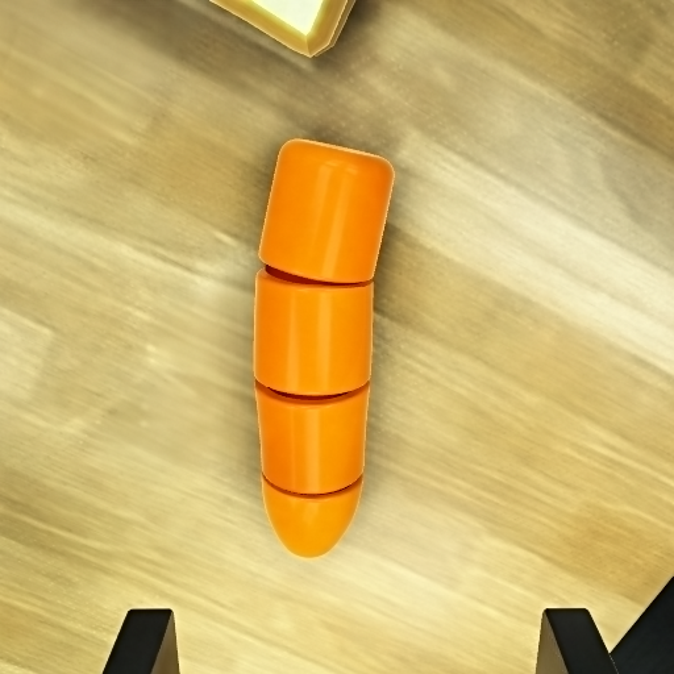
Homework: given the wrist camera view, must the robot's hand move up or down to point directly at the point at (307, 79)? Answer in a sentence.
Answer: To be aimed dead at the point at (307, 79), I should move in my camera view up.
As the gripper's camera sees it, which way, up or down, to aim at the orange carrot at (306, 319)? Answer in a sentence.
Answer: To aim directly at the orange carrot at (306, 319), the end effector must shift, in its own camera frame, up.
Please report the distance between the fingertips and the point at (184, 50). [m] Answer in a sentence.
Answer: The gap between the jaw tips and the point at (184, 50) is about 0.162 metres.
